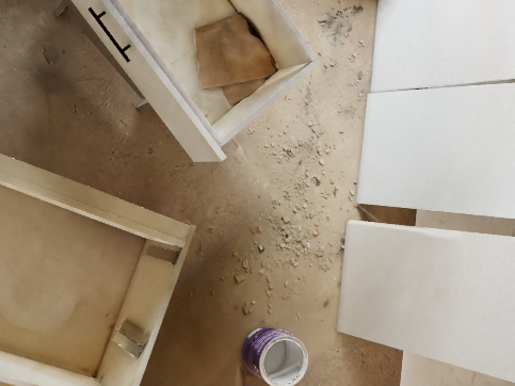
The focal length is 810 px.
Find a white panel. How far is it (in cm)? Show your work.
Pixel: (488, 142)
Opposite edges: (462, 86), (462, 212)
Span in the image = 212 - 86 = 126 px
Actual span ≈ 42.0 cm
Depth = focal length · actual span / span in the image = 810 · 42.0 / 126 = 270.0 cm
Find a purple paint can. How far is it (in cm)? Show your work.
Pixel: (273, 355)
Opposite edges: (247, 337), (303, 374)
Span in the image = √((303 - 247)² + (374 - 337)²) = 67 px
Actual span ≈ 23.7 cm
Depth = focal length · actual span / span in the image = 810 · 23.7 / 67 = 286.5 cm
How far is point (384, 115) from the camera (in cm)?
297.2
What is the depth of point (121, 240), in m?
2.717
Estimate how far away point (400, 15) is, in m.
2.969
